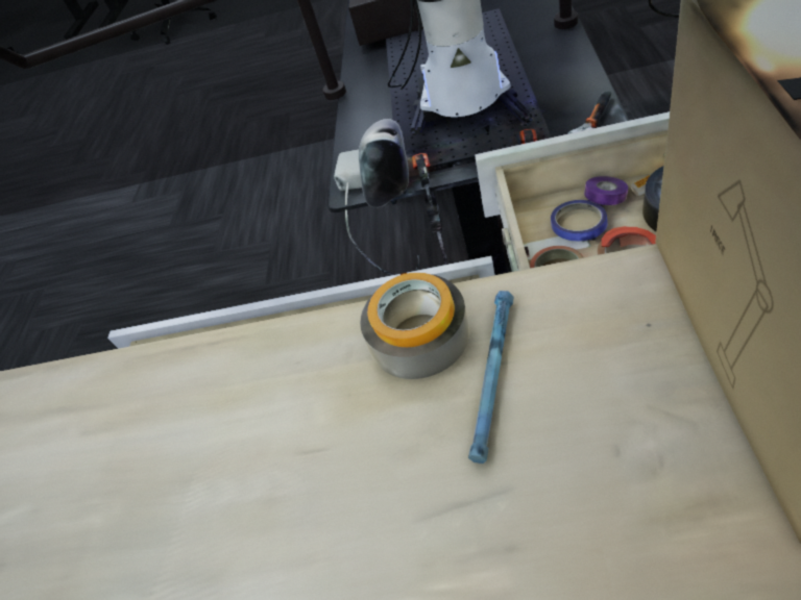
Prompt: Need depth of the blue rod from the camera. (Unit: millimetres)
Response: ~692 mm

Prompt: Need depth of the grey tape roll located at (450, 350) from the camera. (Unit: millimetres)
Response: ~711 mm

Prompt: Need depth of the blue tape roll located at (575, 236) from the camera. (Unit: millimetres)
Response: ~1015 mm

Prompt: Need depth of the orange tape roll located at (410, 338) from the camera. (Unit: millimetres)
Response: ~686 mm

Prompt: Need depth of the adjustable wrench from the camera. (Unit: millimetres)
Response: ~1177 mm

